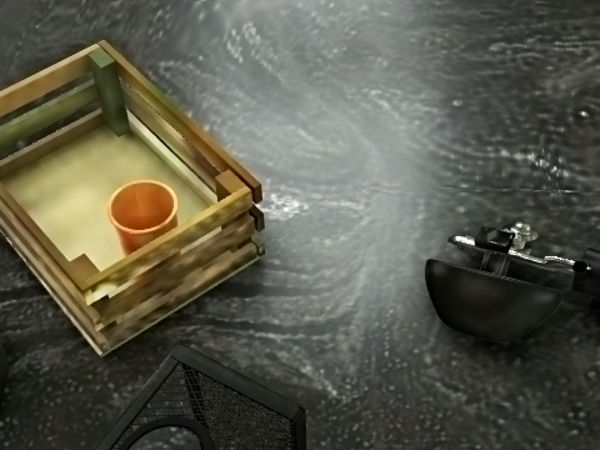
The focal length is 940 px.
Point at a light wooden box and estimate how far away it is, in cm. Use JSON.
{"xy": [48, 210], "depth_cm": 56.6}
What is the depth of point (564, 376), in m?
0.50
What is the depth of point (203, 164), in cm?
53.7
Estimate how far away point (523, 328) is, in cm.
48.9
